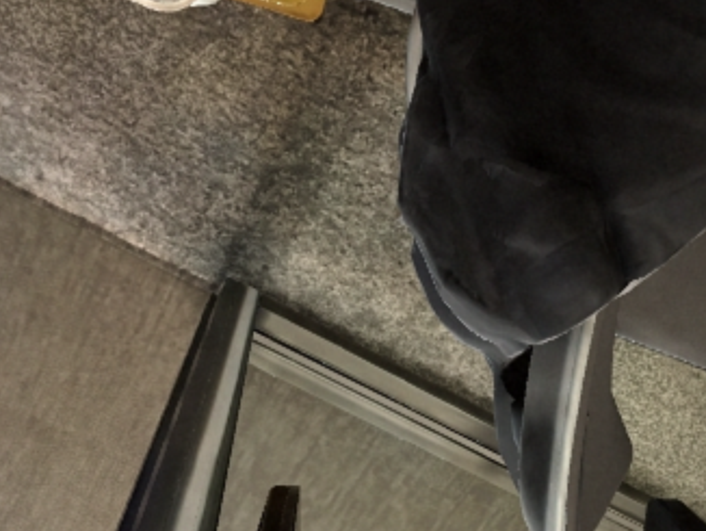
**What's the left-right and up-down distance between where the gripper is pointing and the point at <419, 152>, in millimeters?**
left by 5; up by 80

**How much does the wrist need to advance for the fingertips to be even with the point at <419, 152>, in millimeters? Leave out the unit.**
71

